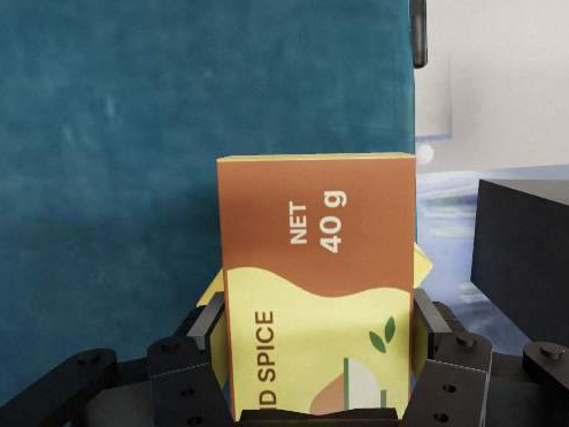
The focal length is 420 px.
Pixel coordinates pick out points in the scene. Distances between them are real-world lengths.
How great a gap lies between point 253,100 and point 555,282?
1.014ft

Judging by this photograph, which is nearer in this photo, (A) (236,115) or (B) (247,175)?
(B) (247,175)

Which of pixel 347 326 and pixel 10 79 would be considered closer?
pixel 347 326

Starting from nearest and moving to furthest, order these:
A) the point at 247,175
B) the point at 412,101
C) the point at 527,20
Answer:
the point at 247,175, the point at 412,101, the point at 527,20

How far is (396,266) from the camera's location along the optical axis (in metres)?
0.128

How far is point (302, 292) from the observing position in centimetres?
13.2

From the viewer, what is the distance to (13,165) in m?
0.249

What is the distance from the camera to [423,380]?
0.081 m

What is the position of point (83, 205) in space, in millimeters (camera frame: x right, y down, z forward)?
(-114, -5, 250)

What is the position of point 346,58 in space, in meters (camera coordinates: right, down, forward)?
(0.034, -0.084, 0.223)

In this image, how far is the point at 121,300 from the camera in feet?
0.854

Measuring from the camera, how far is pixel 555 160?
33.81 inches

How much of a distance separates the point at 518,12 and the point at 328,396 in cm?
93.8

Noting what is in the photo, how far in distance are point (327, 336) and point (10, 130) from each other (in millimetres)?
216

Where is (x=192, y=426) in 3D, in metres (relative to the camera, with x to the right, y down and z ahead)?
(-0.015, 0.036, 0.072)

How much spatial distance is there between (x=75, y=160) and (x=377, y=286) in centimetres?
19.4

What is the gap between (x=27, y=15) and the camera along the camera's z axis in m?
0.232

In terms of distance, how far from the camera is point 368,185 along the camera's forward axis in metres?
0.124

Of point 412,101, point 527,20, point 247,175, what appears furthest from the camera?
point 527,20

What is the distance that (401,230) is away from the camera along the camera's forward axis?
0.125 m

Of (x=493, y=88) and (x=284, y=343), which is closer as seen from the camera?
(x=284, y=343)

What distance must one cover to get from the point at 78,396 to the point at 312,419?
0.051m

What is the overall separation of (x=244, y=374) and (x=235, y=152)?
132 mm
